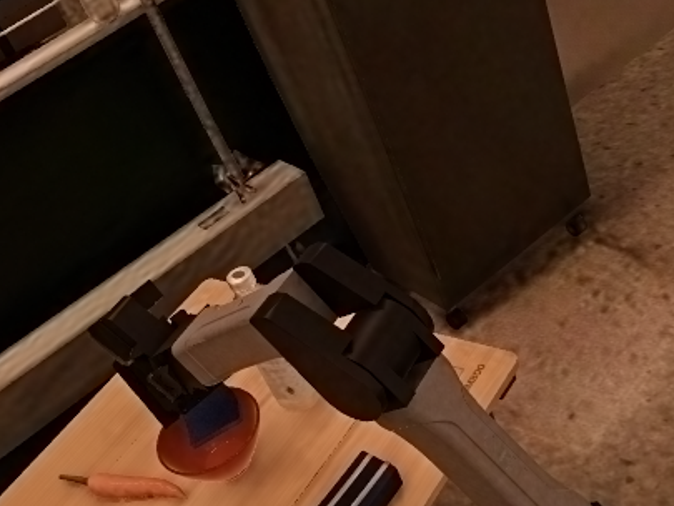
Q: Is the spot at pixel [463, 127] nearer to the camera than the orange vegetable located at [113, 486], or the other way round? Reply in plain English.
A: That's the orange vegetable located at [113, 486].
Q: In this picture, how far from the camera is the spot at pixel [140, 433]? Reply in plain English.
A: 1.25 m or so.
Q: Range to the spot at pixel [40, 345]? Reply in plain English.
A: It's roughly 1.59 m from the lens.
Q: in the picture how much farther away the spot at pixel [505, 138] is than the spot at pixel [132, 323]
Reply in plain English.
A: About 0.88 m.
